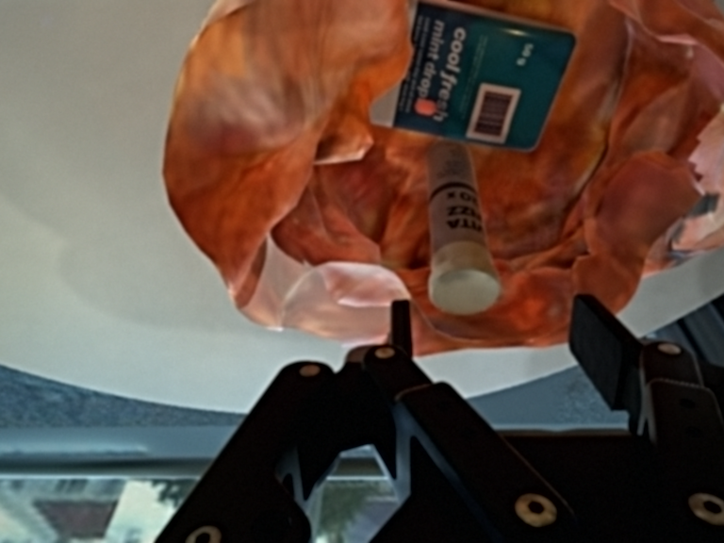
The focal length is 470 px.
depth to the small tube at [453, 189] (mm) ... 247
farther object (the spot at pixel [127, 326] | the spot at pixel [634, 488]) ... spot at pixel [127, 326]
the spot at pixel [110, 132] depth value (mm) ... 302
